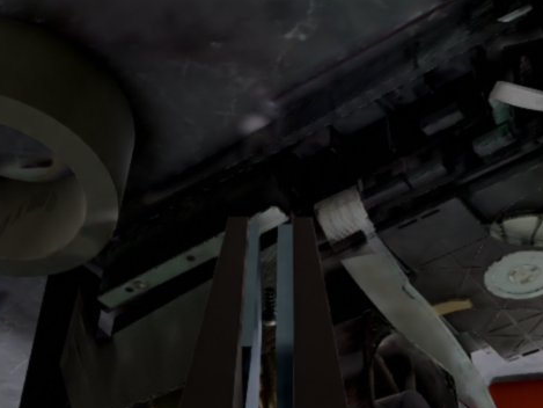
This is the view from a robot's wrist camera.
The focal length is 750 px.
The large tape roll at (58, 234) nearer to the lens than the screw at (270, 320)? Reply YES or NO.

NO

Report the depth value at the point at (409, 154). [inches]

roughly 13.0 inches

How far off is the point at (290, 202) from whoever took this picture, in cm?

roughly 36.2 centimeters

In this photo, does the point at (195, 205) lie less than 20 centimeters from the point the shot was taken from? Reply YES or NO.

NO

